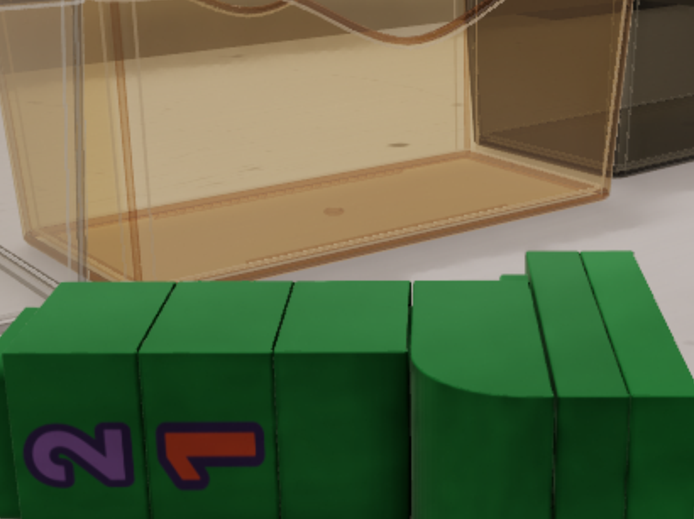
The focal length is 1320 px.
Seen from the camera, the green toy brick located at (219, 502) lies at a depth of 19.6 centimetres.
Weighing the spot at (424, 354) against the spot at (603, 267) for camera distance, the nearer is the spot at (424, 354).
The distance separating the spot at (14, 443) and the green toy brick located at (219, 502) is roughly 3.1 centimetres.
Comparing the spot at (523, 408) and the spot at (329, 323), the smaller distance from the camera belongs to the spot at (523, 408).
Measured point to point, the spot at (99, 369) and the spot at (672, 496) are 8.2 centimetres apart.
Along the camera's viewing axis, the spot at (14, 443) is 19.5 centimetres out.
From the viewpoint of this photo, the spot at (672, 496) is 17.4 centimetres away.
